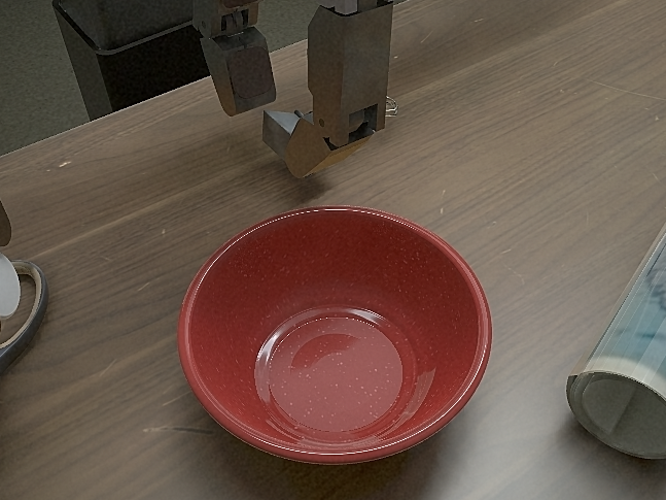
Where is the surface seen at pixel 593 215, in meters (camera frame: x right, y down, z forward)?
(0.175, -0.023, 0.513)

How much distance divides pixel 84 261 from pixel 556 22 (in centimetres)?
44.4

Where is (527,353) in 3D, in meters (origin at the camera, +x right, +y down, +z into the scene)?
(0.113, 0.060, 0.442)

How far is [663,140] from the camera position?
1.844 feet

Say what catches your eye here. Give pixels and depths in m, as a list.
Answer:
- rolled map (663, 310): 0.383 m
- red bowl (381, 300): 0.458 m

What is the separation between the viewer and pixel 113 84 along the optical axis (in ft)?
2.73

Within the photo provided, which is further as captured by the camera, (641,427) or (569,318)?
(569,318)

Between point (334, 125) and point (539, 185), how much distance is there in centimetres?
18.4

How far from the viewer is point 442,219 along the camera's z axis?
0.51m

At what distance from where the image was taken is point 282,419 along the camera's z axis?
1.358ft

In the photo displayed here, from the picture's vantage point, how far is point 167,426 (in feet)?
1.36

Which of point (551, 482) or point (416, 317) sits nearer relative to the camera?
point (551, 482)

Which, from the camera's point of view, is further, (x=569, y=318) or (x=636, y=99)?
(x=636, y=99)

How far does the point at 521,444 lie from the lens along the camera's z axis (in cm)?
40.4

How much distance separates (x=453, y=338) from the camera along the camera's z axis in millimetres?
414

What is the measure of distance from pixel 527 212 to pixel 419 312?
0.12 metres

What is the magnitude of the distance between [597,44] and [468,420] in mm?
380

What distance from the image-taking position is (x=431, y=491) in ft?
1.27
